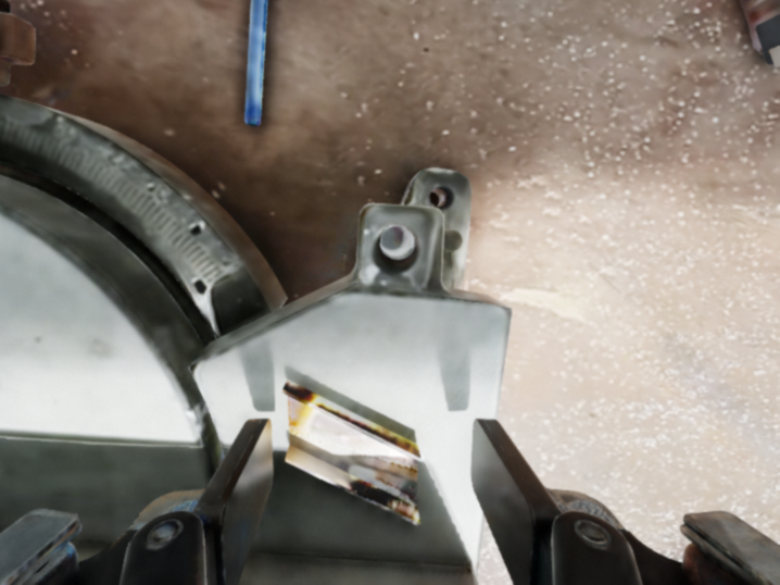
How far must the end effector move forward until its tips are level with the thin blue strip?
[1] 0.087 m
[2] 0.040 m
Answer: 1
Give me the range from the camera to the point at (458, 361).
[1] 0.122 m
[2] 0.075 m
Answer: 1
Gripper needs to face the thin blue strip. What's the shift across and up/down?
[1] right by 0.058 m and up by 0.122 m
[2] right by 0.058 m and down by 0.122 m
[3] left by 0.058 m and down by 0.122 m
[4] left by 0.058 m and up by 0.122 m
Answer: 4
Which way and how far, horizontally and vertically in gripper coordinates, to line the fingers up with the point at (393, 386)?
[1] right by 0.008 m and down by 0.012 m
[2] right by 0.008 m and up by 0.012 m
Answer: 2
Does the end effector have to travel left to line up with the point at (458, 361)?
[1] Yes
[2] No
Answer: 2
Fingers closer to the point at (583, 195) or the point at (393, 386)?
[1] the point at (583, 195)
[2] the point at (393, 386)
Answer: 2
